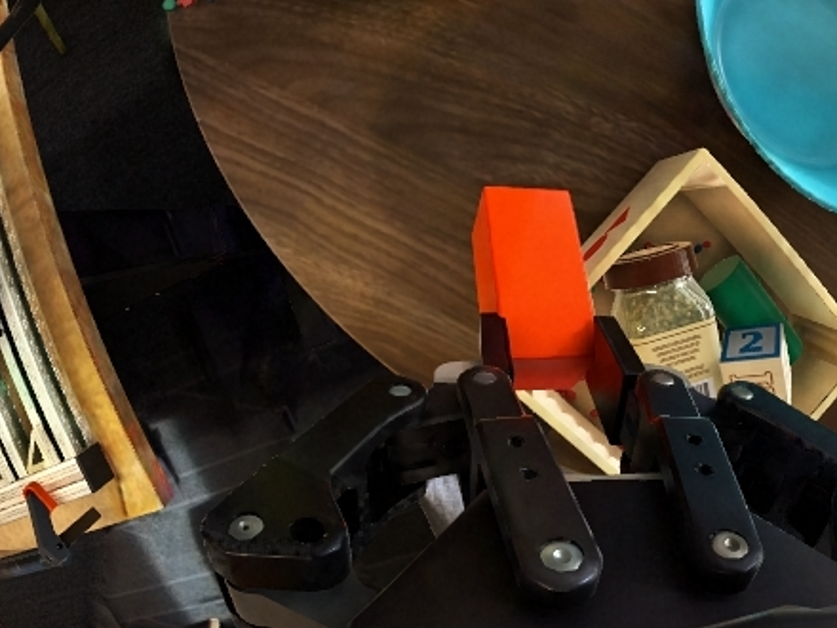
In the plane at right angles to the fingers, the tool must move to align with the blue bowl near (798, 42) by 16 cm to the right and 11 cm up.
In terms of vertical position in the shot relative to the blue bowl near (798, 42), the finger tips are further down.
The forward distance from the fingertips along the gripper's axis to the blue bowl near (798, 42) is 15 cm.
